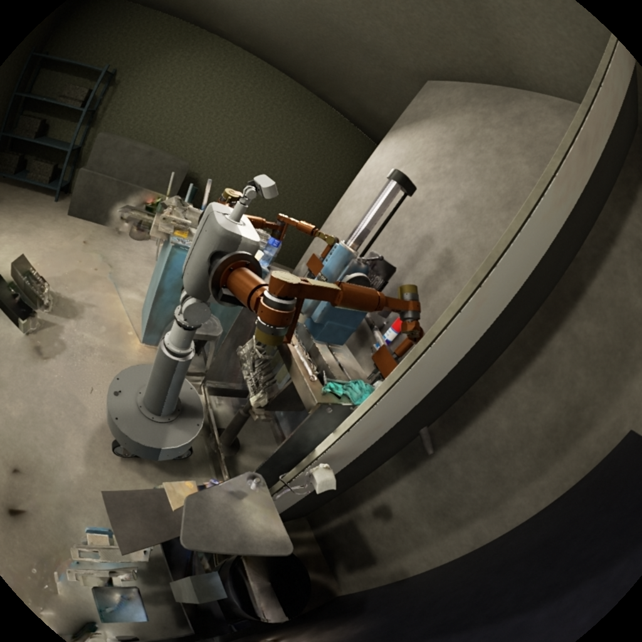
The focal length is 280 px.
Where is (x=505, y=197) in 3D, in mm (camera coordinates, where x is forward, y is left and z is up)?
(1051, -873, 587)

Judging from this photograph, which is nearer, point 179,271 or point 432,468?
point 432,468

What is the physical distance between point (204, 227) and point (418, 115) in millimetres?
1767

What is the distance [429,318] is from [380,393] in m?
0.75

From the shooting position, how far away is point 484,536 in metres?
0.77

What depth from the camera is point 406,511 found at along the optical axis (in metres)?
1.08

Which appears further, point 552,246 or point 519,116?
point 519,116

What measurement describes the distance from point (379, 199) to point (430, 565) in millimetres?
1647

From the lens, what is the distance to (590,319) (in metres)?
0.70

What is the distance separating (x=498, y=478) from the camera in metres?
0.83

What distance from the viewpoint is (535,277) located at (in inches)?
25.89

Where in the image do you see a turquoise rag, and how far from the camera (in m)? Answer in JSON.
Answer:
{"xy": [357, 395], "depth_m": 1.113}

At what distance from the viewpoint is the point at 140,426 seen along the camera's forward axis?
1.09m

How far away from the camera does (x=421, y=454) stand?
1.12 metres

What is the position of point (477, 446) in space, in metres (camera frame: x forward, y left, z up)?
(0.945, -0.634, -0.507)

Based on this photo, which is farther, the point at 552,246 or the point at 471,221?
the point at 471,221

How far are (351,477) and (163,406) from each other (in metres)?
0.95

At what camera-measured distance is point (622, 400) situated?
54.3 cm
